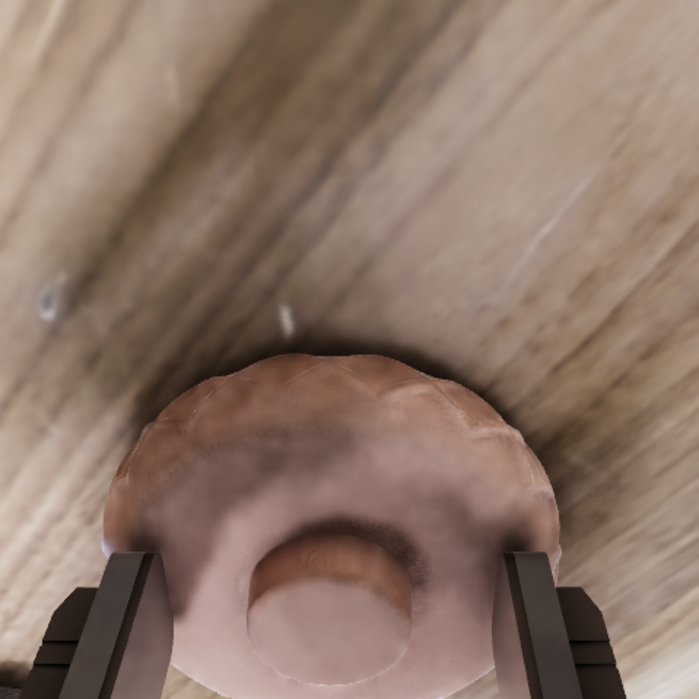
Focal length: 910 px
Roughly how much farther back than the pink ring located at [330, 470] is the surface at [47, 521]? 30 mm
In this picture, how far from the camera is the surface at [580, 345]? 140 mm
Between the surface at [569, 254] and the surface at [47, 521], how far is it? 101 mm
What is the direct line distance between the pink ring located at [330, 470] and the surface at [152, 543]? 32 mm
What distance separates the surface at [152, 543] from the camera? 141 mm
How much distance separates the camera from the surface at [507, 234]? 131 mm
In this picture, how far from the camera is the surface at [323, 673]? 142 mm
